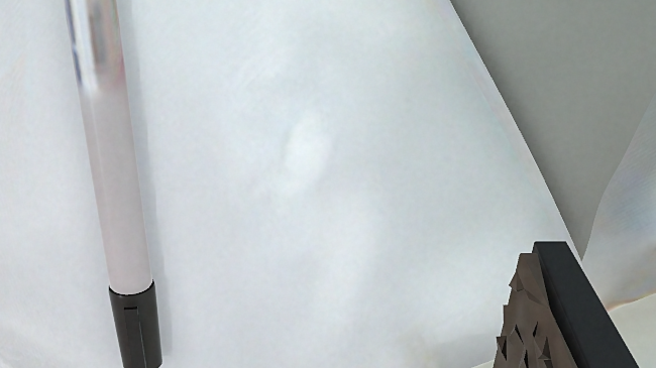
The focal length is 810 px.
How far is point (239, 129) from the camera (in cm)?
26.0
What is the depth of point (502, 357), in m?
0.111
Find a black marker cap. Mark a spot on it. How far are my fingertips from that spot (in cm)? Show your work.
Where the fingertips would meet: at (214, 319), depth ≈ 11.2 cm
Black marker cap: at (131, 339), depth ≈ 27.8 cm
Forward = object depth - fingertip depth = 27.8 - 11.2 = 16.6 cm
Right of the fingertips ≈ -4.0 cm
Down from the fingertips ≈ 2.8 cm
Distance = sqrt(forward^2 + right^2 + down^2) = sqrt(16.6^2 + (-4.0)^2 + 2.8^2) = 17.3 cm
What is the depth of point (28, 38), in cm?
24.3
